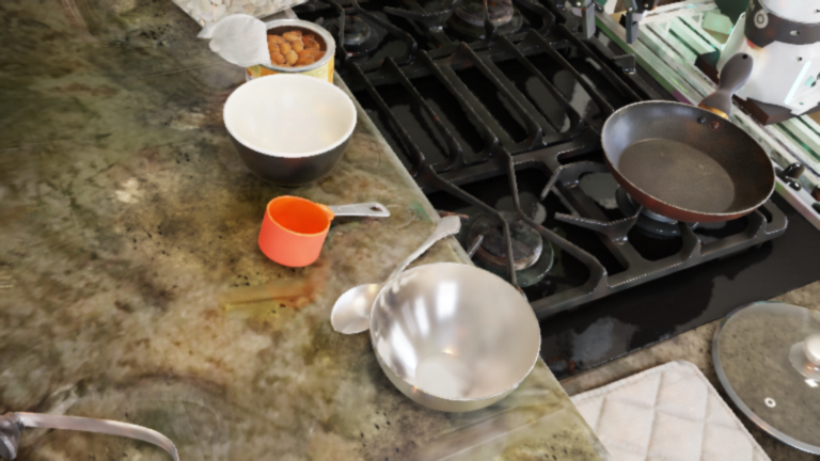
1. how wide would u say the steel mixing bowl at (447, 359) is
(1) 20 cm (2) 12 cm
(2)
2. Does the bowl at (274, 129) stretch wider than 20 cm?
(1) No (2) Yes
(1)
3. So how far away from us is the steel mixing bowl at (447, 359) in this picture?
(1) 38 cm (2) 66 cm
(2)
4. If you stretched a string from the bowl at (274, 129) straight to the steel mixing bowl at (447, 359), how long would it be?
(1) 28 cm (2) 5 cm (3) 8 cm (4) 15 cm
(1)
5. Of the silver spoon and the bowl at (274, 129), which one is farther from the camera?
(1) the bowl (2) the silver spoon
(1)
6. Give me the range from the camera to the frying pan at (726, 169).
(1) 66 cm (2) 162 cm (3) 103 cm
(3)
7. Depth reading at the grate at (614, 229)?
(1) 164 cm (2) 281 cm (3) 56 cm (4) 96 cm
(4)
